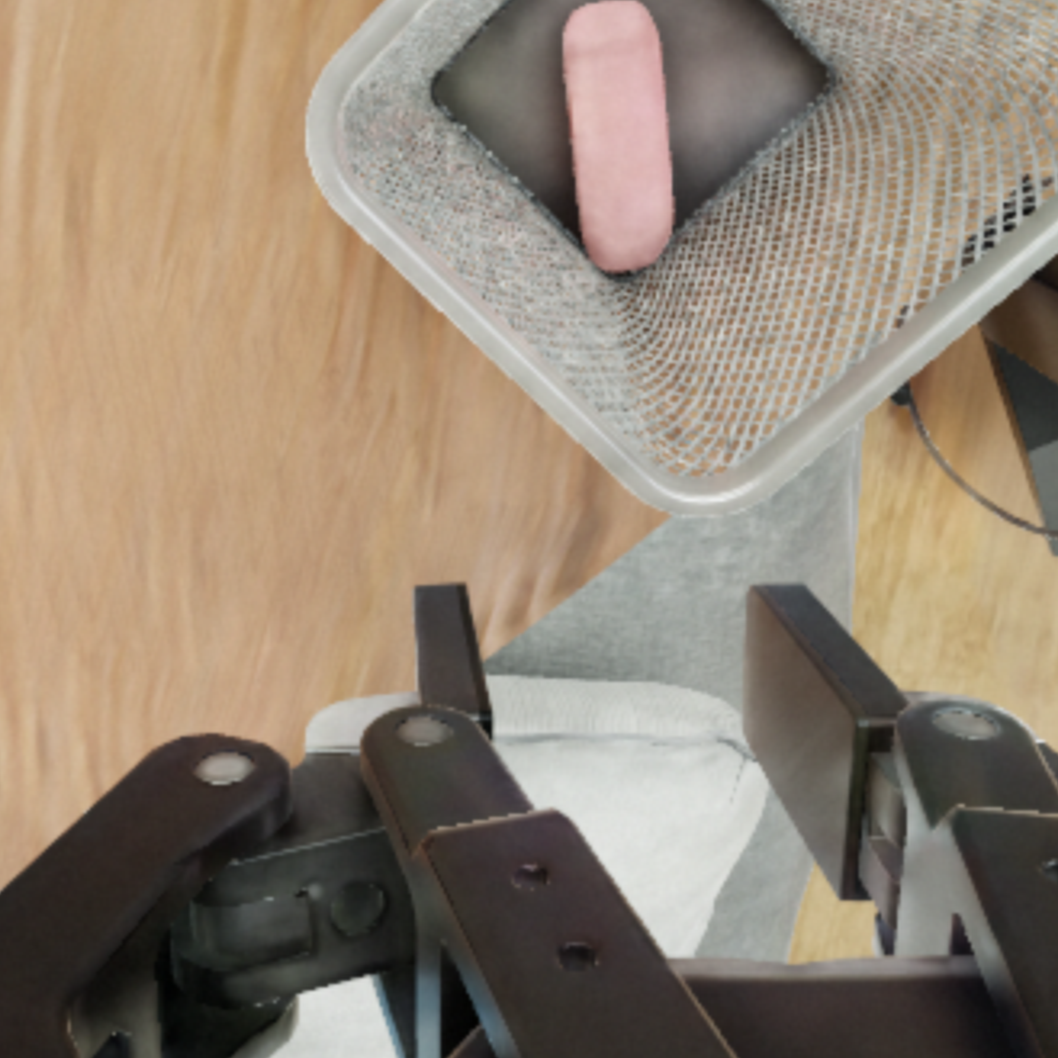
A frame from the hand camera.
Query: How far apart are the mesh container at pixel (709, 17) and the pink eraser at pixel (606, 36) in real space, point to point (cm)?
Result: 2.6 centimeters.
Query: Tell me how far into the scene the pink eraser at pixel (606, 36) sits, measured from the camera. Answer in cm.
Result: 27.7 centimeters.
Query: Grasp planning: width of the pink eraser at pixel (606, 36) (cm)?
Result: 2.1 centimeters.
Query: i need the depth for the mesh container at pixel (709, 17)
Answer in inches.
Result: 11.2 inches.
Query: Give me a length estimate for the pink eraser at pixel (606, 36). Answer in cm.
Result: 5.9 centimeters.
